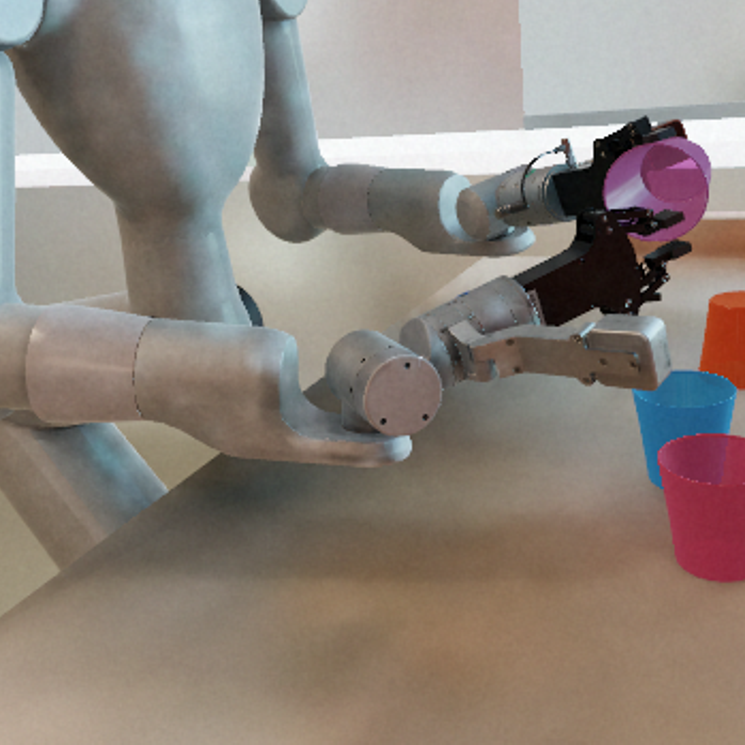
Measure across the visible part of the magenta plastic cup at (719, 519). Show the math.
True size ~ 10.5 cm
Endpoints: (719, 433), (719, 582)
Apparent size = 582 - 433 = 149 px
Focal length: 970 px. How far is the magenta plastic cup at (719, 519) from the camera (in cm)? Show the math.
Distance = focal length * true size / apparent size = 970 * 10.5 / 149 = 68.4 cm
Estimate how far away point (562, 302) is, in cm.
71.6
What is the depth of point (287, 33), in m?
1.14
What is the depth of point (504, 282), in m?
0.70
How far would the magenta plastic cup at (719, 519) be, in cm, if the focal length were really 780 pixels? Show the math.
Distance = focal length * true size / apparent size = 780 * 10.5 / 149 = 55.0 cm
